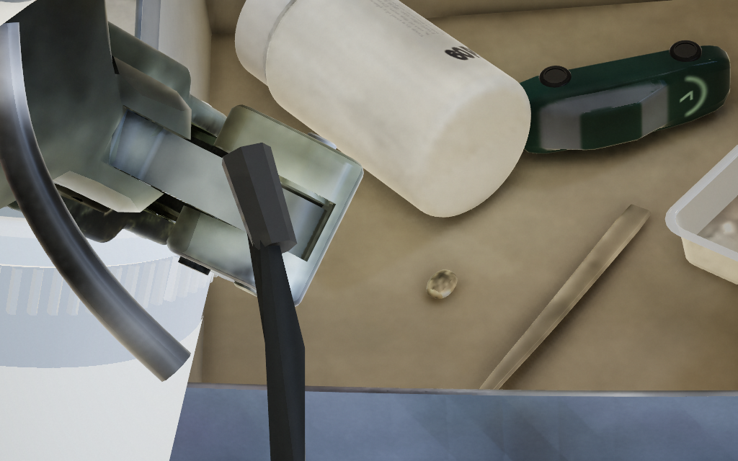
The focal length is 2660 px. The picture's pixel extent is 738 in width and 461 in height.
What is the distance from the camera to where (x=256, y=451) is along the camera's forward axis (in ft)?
2.188

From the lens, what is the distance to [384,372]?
0.805 meters

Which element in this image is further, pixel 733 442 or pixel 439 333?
pixel 439 333

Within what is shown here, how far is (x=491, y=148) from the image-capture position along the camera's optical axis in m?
0.838

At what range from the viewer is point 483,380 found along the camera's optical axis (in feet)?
2.623

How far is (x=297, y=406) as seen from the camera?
1.129 ft

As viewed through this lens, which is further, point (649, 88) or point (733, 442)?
point (649, 88)

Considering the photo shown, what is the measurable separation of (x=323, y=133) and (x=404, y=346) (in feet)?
0.274

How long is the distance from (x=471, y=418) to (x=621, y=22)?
11.44 inches

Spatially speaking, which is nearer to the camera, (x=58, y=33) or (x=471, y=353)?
(x=58, y=33)

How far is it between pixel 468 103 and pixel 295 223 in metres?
0.390

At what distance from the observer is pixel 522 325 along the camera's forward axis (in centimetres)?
81.4

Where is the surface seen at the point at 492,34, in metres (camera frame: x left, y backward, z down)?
(-0.042, -0.911, -0.067)

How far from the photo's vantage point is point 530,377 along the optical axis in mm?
799

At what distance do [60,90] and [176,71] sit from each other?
0.070 meters

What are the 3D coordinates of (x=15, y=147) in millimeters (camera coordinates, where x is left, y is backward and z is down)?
(49, -367, -11)

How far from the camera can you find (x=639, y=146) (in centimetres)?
86.6

